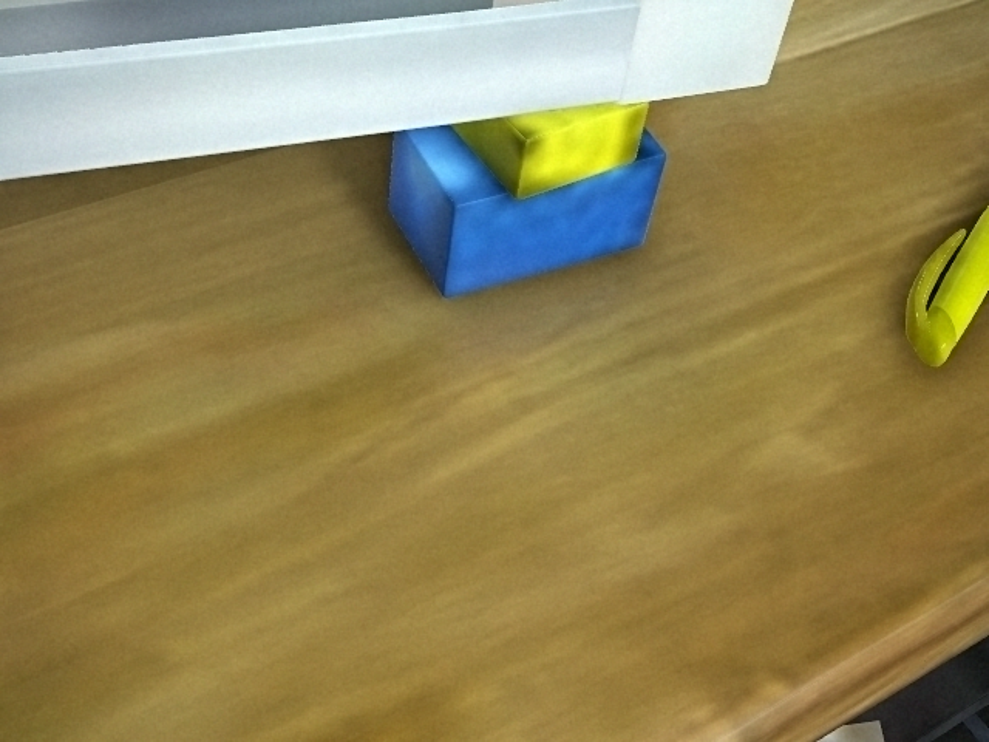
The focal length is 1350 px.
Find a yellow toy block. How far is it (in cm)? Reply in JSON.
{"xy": [570, 163], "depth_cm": 32.3}
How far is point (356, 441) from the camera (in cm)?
31.1
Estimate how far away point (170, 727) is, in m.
0.260
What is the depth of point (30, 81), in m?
0.263
